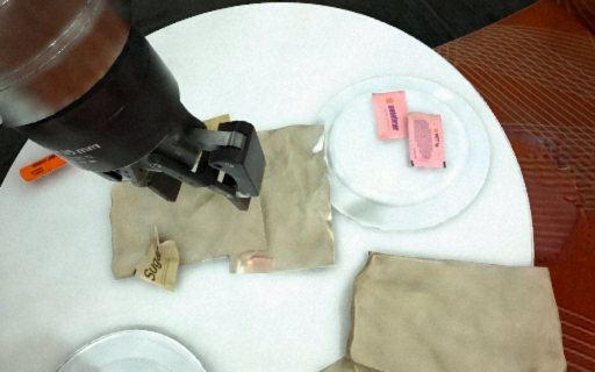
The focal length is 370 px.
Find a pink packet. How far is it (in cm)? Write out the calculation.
Location: (421, 124)
Edge pixels: (409, 141), (443, 139)
Span in pixels = sqrt((443 - 409)**2 + (141 - 139)**2) = 34 px
True span ~ 3.5 cm
Depth = focal length * true span / span in pixels = 370 * 3.5 / 34 = 38.1 cm
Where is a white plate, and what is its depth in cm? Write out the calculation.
Location: (382, 183)
Edge pixels: (326, 154), (489, 154)
Span in pixels = 489 - 326 = 163 px
True span ~ 16.5 cm
Depth = focal length * true span / span in pixels = 370 * 16.5 / 163 = 37.5 cm
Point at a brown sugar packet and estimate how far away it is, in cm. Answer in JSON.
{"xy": [162, 260], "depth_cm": 37.6}
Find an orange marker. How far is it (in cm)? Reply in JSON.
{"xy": [42, 164], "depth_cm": 44.5}
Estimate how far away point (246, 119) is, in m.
0.448
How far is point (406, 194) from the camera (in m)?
0.361
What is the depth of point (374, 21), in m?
0.481
